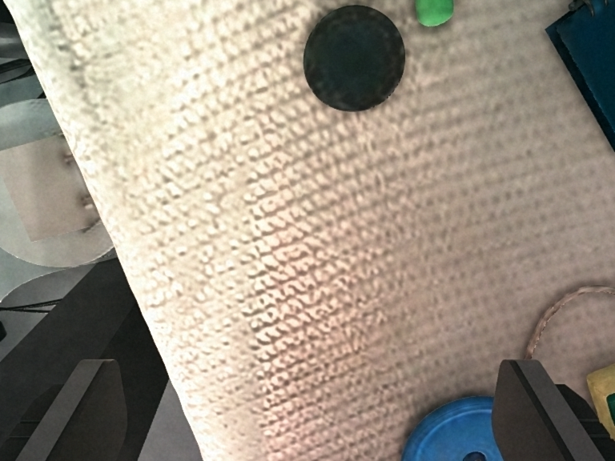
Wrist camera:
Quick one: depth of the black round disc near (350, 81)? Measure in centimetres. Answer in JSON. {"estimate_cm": 30.4}
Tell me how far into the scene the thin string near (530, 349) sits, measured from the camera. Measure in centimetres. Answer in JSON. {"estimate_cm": 35.9}
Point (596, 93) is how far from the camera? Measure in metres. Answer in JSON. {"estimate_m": 0.301}
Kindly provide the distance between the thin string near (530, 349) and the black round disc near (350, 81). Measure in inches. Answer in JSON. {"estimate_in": 8.6}
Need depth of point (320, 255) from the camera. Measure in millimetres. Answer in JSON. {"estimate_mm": 340}
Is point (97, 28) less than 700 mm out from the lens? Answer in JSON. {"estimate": true}
